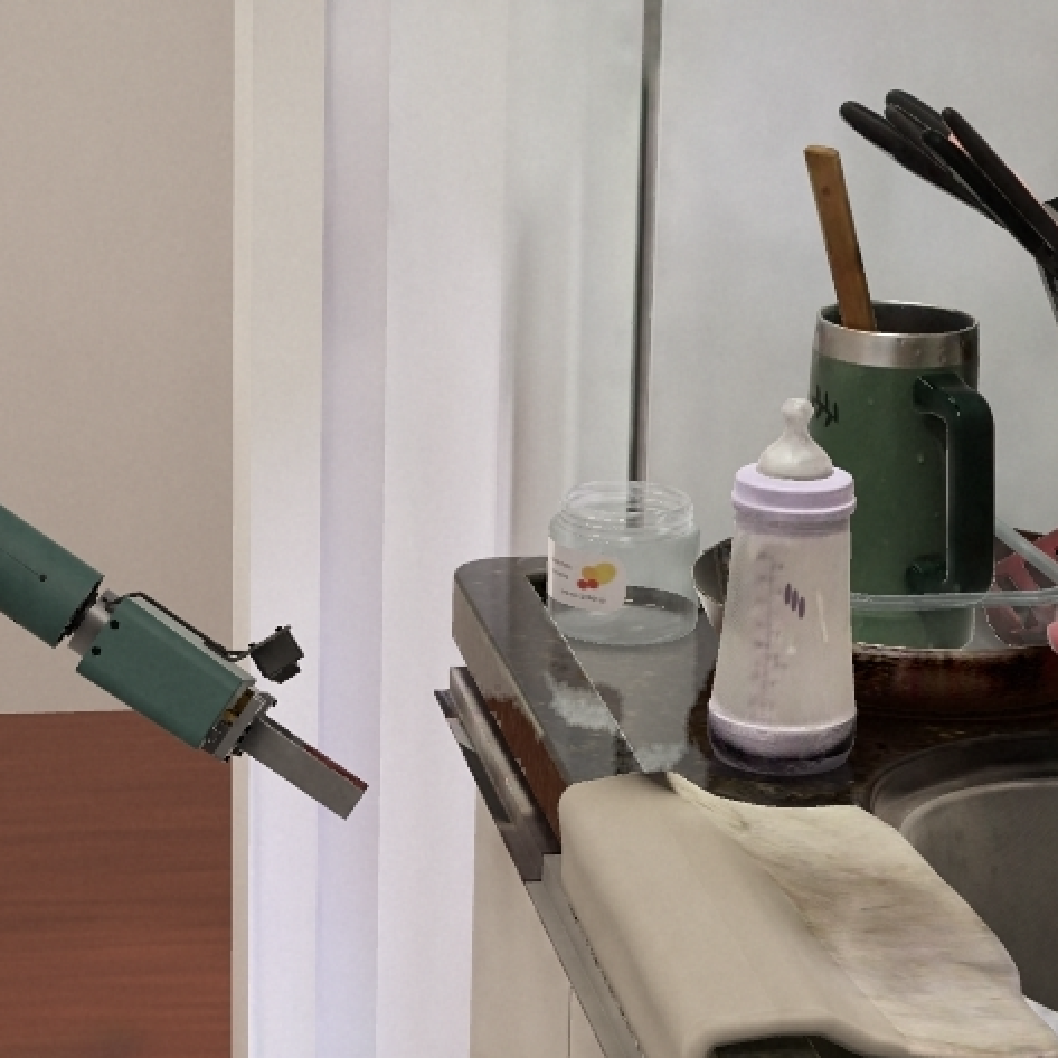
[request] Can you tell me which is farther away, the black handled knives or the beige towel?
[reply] The black handled knives, I'd say.
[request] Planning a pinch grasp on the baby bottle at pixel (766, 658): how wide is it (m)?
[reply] About 0.06 meters.
